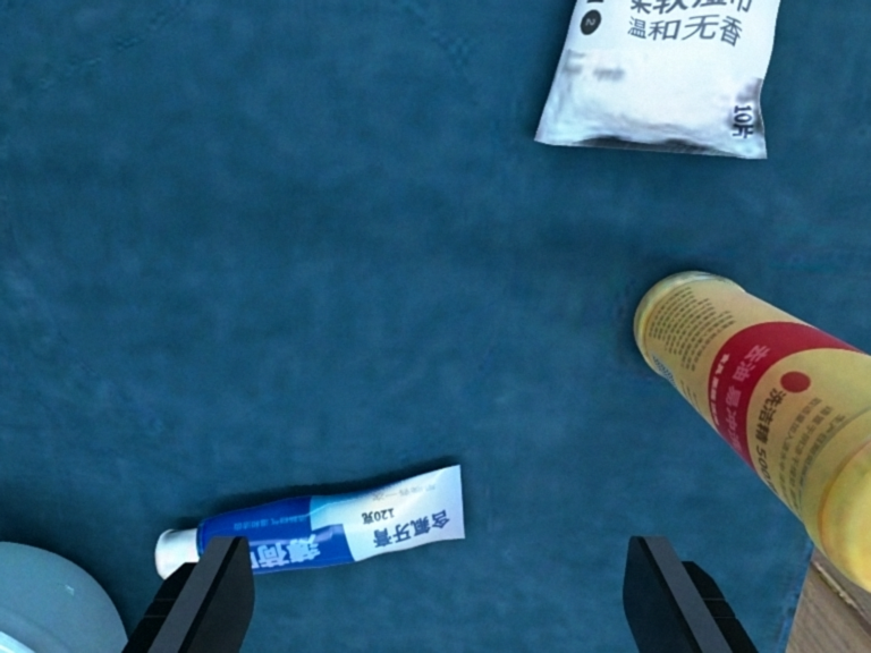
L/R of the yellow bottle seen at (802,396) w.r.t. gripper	right
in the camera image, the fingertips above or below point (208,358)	below
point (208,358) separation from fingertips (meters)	0.25
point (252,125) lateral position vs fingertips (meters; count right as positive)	-0.10
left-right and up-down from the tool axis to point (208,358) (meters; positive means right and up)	(-0.14, -0.04)
